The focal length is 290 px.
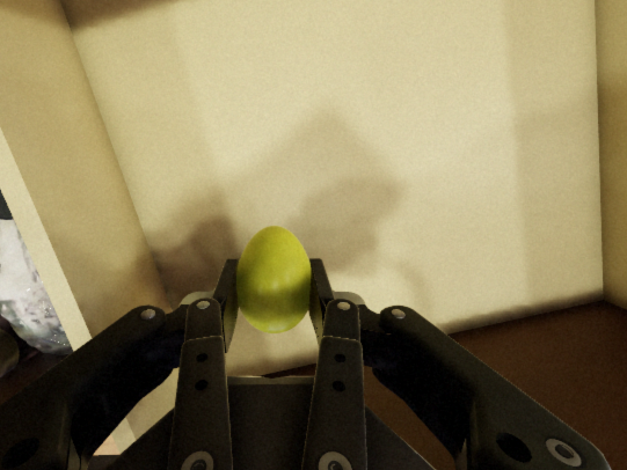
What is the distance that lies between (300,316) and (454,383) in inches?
2.71

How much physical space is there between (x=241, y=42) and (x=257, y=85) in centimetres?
2.4

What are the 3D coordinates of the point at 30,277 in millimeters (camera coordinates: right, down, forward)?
(-274, 40, 244)

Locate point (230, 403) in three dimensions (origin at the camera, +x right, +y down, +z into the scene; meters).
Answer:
(-0.022, 0.041, 0.070)

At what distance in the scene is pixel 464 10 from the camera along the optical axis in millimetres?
166

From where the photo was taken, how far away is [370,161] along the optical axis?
0.179m

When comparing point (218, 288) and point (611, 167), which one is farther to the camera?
point (611, 167)

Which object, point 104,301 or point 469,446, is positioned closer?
point 469,446

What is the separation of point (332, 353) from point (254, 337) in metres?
0.132

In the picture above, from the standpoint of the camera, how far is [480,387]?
3.14 inches

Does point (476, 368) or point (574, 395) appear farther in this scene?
point (574, 395)

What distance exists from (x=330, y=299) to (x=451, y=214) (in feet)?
0.380

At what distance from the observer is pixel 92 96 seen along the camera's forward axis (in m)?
0.148

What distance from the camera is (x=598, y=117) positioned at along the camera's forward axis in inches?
7.46

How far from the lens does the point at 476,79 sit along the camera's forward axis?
176mm

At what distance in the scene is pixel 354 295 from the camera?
4.87 inches

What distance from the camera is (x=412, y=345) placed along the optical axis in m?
0.096
